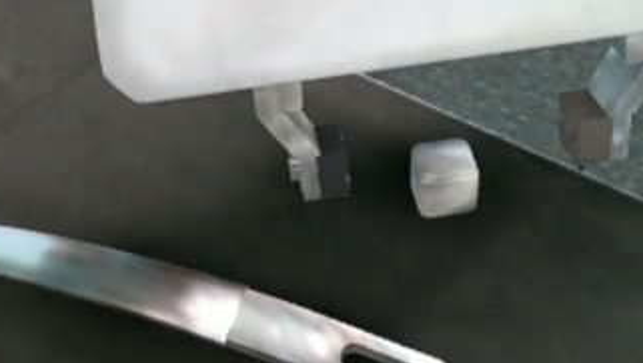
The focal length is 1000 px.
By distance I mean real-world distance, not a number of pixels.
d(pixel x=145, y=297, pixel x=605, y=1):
15 centimetres
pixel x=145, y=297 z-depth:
29 centimetres
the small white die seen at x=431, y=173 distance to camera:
32 centimetres
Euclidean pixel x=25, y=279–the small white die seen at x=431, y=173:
13 centimetres
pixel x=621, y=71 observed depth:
31 centimetres
